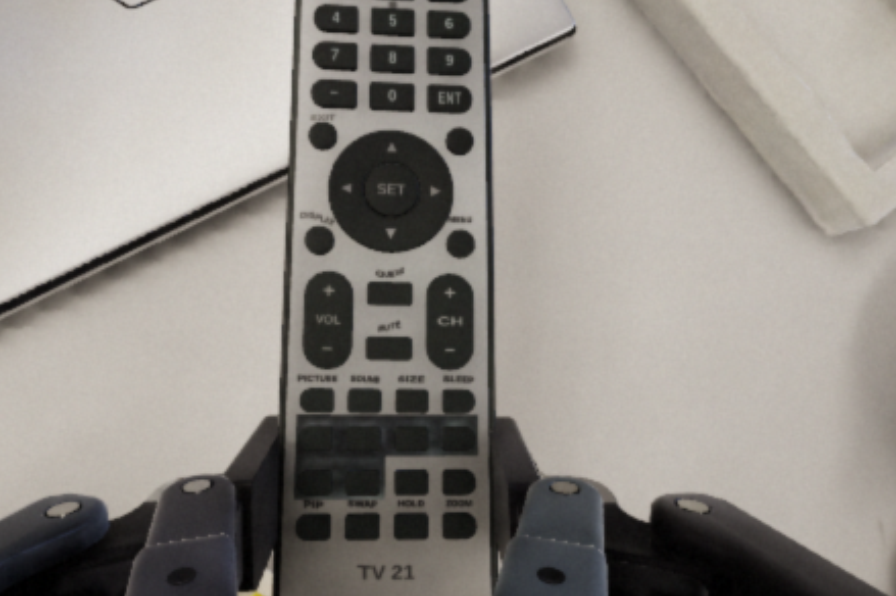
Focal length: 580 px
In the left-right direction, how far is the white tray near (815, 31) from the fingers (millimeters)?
right: 198 mm
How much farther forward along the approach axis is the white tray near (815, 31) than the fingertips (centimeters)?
14.5 cm
